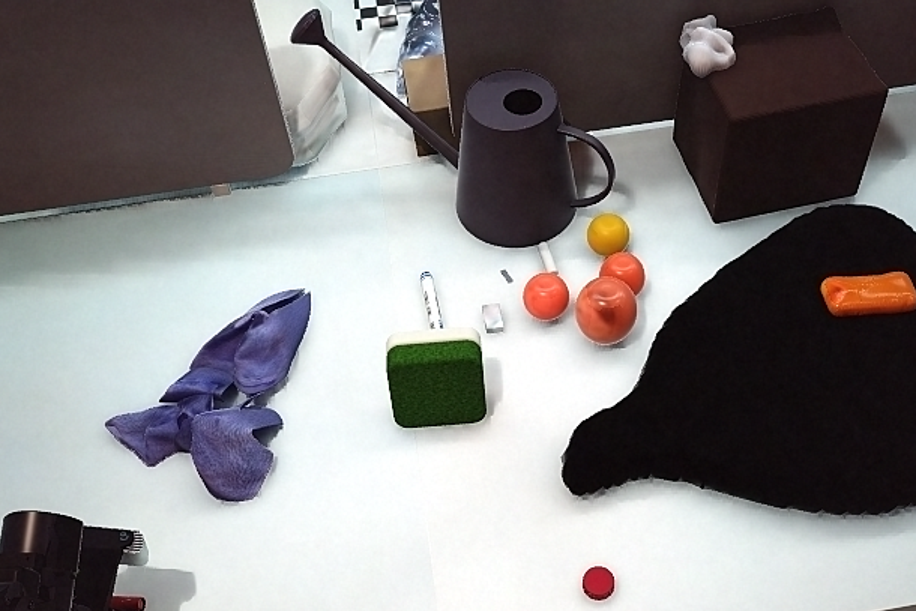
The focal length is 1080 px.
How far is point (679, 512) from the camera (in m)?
1.103
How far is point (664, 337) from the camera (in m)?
1.162
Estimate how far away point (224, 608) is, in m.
1.057
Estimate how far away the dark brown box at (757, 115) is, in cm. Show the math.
Actual size ≈ 25.9 cm
Endpoints: (674, 122), (884, 106)
Apparent size = √((884 − 674)² + (122 − 106)²) = 211 px
Distance = focal length × actual size ÷ apparent size = 1080 × 25.9 ÷ 211 = 132.6 cm
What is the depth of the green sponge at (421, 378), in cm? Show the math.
Actual size ≈ 10.0 cm
Endpoints: (387, 381), (483, 373)
Apparent size = √((483 − 387)² + (381 − 373)²) = 96 px
Distance = focal length × actual size ÷ apparent size = 1080 × 10.0 ÷ 96 = 112.5 cm
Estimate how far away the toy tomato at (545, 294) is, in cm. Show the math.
Actual size ≈ 5.4 cm
Endpoints: (545, 273), (545, 320)
Apparent size = 320 − 273 = 47 px
Distance = focal length × actual size ÷ apparent size = 1080 × 5.4 ÷ 47 = 124.1 cm
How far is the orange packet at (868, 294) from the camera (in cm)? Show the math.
Actual size ≈ 9.8 cm
Endpoints: (823, 298), (915, 291)
Apparent size = √((915 − 823)² + (298 − 291)²) = 92 px
Distance = focal length × actual size ÷ apparent size = 1080 × 9.8 ÷ 92 = 115.0 cm
